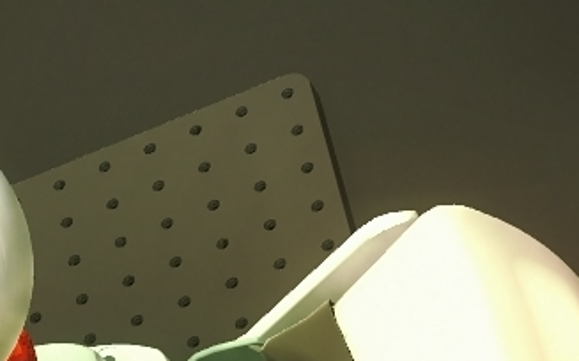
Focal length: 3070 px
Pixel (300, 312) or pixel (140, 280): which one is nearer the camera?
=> pixel (300, 312)
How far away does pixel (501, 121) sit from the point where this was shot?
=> 1.51 meters
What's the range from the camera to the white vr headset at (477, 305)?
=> 1.17 meters
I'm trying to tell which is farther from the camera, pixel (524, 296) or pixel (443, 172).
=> pixel (443, 172)
